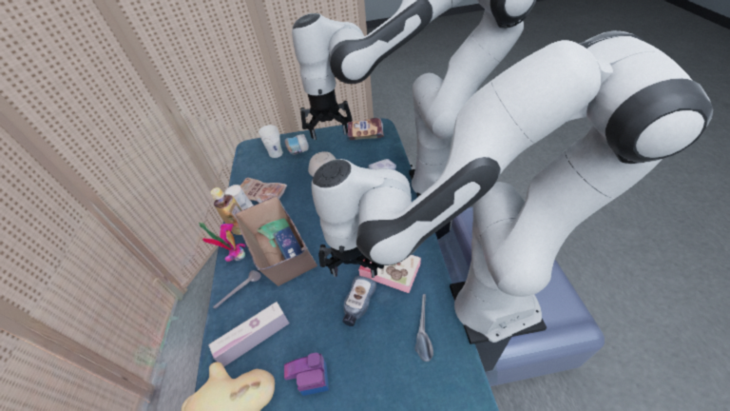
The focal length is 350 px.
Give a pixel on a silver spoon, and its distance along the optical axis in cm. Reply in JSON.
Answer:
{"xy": [425, 345], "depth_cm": 90.6}

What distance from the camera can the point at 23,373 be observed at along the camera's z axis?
3.455 ft

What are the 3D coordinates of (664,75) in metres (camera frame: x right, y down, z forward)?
(0.350, -0.152, 0.409)

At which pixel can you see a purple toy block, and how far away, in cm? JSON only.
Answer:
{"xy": [306, 387], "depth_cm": 82.3}

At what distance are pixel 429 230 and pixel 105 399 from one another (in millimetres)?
1529

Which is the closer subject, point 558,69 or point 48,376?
point 558,69

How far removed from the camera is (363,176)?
60.2 centimetres

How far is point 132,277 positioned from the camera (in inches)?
61.63

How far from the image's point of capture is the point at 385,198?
1.923ft

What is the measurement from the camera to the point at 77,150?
128.7cm

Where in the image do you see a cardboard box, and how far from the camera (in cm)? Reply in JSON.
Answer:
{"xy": [258, 218], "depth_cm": 117.8}

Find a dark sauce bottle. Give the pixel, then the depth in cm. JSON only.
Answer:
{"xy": [367, 288], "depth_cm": 99.8}

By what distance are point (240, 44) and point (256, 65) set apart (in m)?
0.117

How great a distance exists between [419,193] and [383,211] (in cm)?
71.8

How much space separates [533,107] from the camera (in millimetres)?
451

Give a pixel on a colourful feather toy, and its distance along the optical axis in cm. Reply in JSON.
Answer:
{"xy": [224, 232], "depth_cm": 115.3}

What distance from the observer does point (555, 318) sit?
129.4 centimetres

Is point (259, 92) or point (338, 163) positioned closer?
point (338, 163)

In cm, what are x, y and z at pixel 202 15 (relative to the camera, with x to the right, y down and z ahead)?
(-66.5, -77.8, 143.9)

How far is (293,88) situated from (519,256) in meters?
1.560

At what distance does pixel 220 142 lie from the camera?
181.1cm

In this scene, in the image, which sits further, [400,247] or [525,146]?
[400,247]
